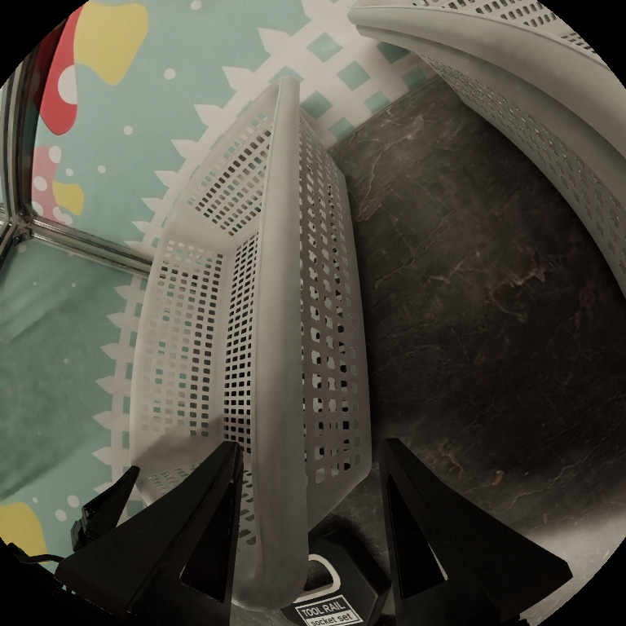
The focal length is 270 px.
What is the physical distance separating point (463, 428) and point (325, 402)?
0.078 m

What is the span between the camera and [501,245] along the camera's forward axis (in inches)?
4.89

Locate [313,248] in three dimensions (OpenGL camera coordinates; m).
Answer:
(0.000, 0.034, -0.138)

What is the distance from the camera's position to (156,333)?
267mm

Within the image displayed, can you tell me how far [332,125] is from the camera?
0.920 feet

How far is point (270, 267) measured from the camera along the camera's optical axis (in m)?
0.082

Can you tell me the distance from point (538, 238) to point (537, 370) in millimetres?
73

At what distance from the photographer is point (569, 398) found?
8.1 centimetres

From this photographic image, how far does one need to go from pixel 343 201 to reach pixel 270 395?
18.7 cm

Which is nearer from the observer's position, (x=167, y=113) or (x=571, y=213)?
(x=571, y=213)

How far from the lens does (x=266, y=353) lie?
0.238 feet

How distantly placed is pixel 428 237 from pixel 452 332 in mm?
66

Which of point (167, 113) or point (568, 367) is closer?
point (568, 367)

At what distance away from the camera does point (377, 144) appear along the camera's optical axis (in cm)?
21.7

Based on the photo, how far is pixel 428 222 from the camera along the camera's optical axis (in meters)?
0.164

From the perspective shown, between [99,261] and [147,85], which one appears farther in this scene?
[99,261]

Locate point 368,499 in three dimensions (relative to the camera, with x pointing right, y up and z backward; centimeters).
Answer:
(3.6, -12.2, -14.1)
